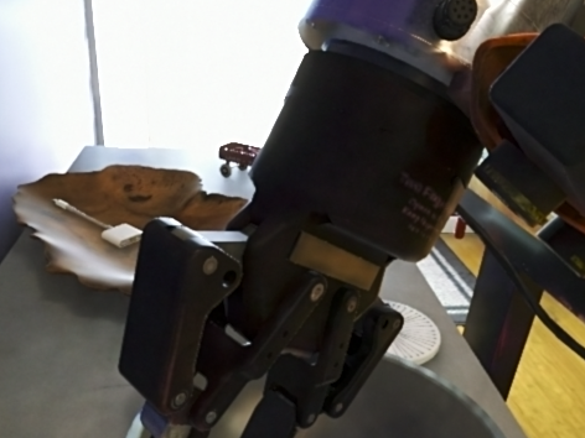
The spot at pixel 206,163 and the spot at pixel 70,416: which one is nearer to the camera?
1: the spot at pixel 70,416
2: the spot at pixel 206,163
1
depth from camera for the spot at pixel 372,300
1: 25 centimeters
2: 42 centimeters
1
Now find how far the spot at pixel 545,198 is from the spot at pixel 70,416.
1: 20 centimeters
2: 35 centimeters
2
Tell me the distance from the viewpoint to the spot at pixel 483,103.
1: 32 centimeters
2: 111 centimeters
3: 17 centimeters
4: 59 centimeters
3
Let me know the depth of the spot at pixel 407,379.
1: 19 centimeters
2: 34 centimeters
2
